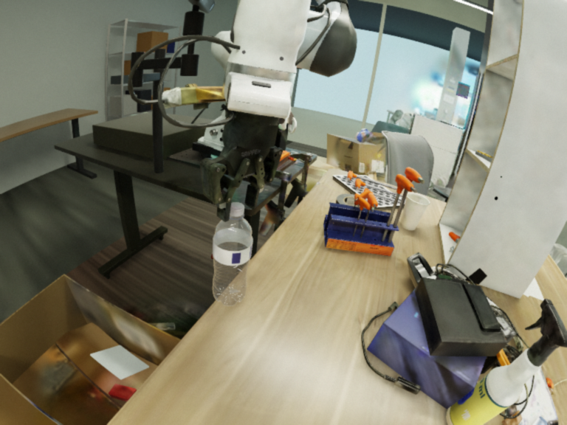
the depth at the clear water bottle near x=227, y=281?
453 mm.

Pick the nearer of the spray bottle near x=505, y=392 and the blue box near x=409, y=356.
The spray bottle.

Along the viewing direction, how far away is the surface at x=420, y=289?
441 mm.

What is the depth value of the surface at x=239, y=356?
396 mm.

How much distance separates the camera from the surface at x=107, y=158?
844 mm.

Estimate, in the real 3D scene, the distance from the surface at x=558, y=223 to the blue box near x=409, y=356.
572 mm.

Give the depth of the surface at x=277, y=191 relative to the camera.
779 mm.

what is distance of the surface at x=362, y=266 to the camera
650 mm.

